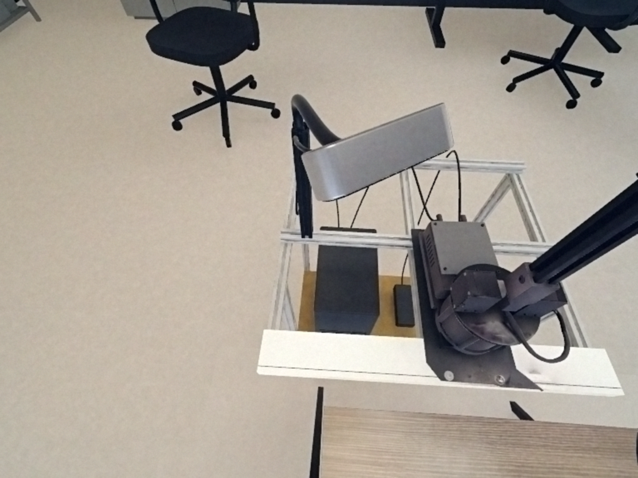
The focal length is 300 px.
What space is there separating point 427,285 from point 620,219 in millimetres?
285

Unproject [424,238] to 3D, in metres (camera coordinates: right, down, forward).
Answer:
(0.177, -0.001, 0.510)

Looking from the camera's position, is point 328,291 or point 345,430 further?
point 328,291

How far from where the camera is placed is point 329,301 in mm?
732

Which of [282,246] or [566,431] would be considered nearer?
[566,431]

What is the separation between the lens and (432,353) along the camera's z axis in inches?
17.05

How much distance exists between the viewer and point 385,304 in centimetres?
104.1

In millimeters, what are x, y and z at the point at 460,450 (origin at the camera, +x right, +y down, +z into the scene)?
(172, 257, 369)

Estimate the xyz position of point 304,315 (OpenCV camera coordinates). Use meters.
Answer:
(-0.049, 0.259, 1.022)

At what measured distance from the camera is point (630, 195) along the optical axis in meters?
0.201

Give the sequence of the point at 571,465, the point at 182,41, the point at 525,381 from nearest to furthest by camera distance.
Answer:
the point at 571,465 → the point at 525,381 → the point at 182,41

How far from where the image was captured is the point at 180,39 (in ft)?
4.737

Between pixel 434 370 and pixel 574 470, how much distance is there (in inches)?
7.07

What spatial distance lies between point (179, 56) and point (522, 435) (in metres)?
1.755

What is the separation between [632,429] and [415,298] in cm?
29.8

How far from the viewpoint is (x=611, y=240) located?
229mm

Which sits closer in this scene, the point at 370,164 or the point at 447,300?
the point at 370,164

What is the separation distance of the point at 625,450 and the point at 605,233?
0.343 meters

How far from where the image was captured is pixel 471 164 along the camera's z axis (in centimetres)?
64.9

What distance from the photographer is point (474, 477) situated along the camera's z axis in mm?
354

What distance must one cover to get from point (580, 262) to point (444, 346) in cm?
21.9

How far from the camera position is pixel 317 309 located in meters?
0.722

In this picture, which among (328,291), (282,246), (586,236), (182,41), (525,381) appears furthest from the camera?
(182,41)
